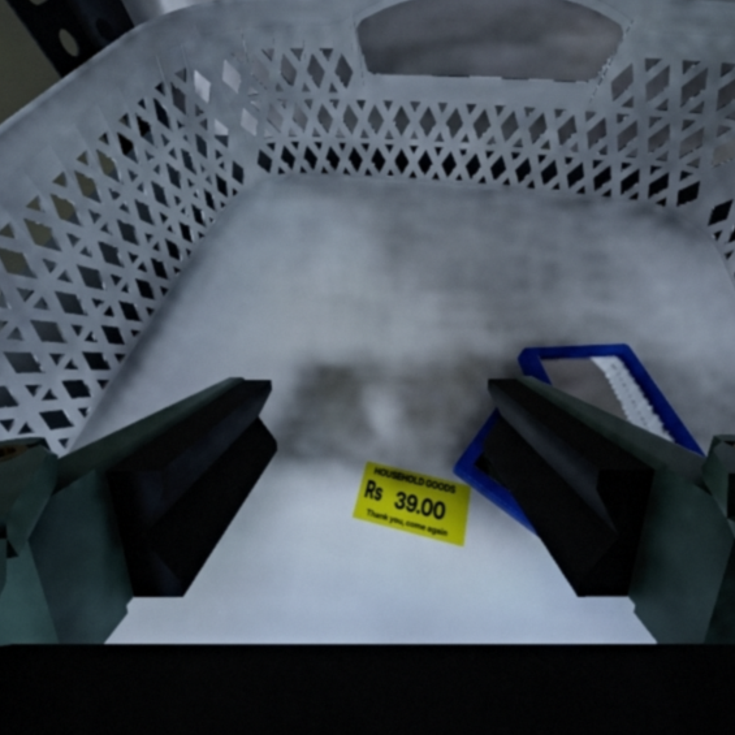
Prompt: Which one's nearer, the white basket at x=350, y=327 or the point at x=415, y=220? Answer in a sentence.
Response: In the depth comparison of the white basket at x=350, y=327 and the point at x=415, y=220, the closer one is the white basket at x=350, y=327.

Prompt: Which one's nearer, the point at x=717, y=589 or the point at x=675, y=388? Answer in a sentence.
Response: In the depth comparison of the point at x=717, y=589 and the point at x=675, y=388, the closer one is the point at x=717, y=589.

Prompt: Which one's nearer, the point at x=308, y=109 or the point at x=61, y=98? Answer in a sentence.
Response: In the depth comparison of the point at x=308, y=109 and the point at x=61, y=98, the closer one is the point at x=61, y=98.

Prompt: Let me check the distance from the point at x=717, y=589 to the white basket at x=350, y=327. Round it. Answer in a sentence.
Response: The Euclidean distance from the point at x=717, y=589 to the white basket at x=350, y=327 measures 12 cm.

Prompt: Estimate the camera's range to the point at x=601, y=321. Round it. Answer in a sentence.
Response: Seen from the camera, the point at x=601, y=321 lies at a depth of 14 cm.

